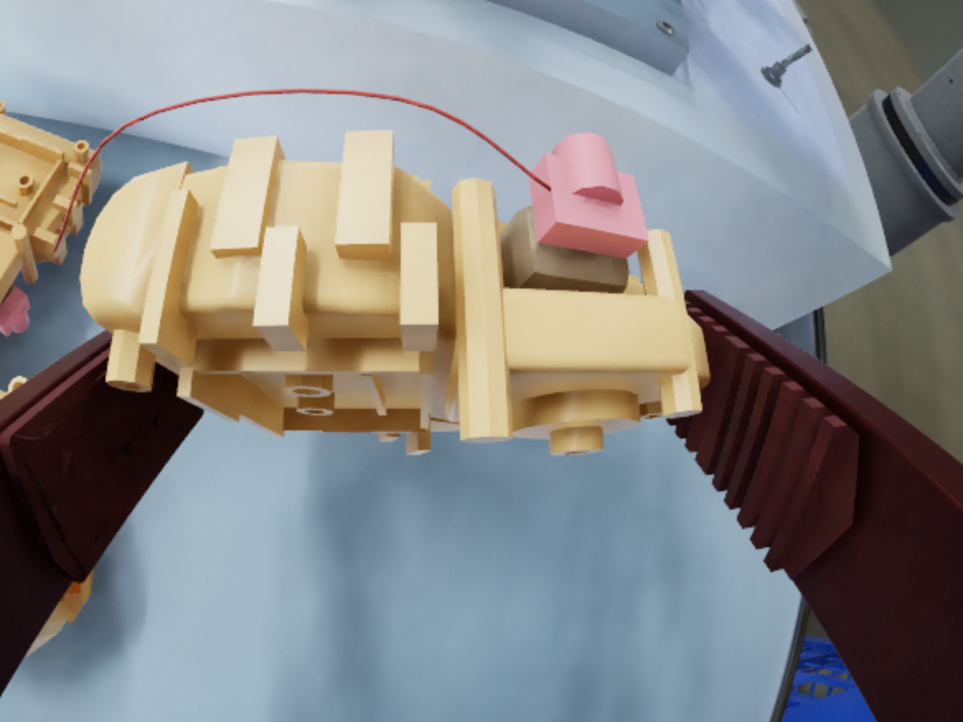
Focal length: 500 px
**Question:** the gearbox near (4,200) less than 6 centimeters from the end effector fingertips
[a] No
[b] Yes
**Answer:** [a] No

